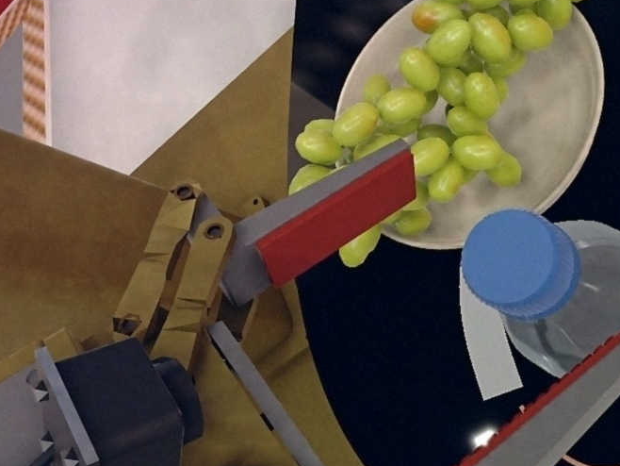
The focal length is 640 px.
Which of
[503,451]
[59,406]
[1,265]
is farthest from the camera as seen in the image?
[1,265]

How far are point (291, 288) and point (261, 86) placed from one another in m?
0.246

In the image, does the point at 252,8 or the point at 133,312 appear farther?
the point at 252,8

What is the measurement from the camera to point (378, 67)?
0.497 metres

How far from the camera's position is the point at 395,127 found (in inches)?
16.56

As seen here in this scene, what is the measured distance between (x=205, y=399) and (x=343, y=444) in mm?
437

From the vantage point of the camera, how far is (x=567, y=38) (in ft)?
1.370

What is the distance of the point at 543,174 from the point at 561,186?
4.3 centimetres

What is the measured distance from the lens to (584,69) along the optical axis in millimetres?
407

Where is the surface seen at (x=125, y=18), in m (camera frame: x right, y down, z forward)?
(-0.402, -0.472, 1.467)

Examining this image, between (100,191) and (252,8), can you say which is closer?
(100,191)

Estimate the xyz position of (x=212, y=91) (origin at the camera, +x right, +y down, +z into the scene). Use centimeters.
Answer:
(-18.1, -26.5, 123.6)

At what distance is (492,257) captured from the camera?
0.181 m

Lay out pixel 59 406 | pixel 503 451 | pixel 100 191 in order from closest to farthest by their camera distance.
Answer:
pixel 59 406, pixel 503 451, pixel 100 191

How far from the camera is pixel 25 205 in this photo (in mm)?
442

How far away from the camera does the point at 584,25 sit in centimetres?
38.6

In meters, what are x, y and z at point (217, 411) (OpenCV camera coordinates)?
(-0.022, 0.042, 0.155)

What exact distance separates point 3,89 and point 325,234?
1743 mm

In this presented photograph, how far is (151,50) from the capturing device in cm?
138.2

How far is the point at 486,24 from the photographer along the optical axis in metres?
0.361

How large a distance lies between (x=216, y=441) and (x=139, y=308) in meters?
0.042

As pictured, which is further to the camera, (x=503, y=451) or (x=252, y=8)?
(x=252, y=8)

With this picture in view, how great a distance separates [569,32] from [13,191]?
1.247 ft
